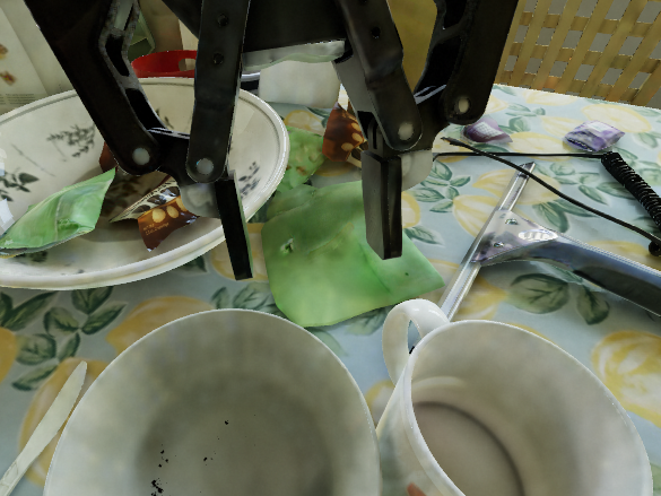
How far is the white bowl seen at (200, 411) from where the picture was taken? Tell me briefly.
About 22.3 cm.
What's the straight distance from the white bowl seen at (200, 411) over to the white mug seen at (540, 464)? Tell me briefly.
I get 18.6 cm.
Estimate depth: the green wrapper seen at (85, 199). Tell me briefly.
Roughly 29.6 cm.
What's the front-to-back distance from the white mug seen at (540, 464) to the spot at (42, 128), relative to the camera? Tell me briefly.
Around 15.9 cm, I think.
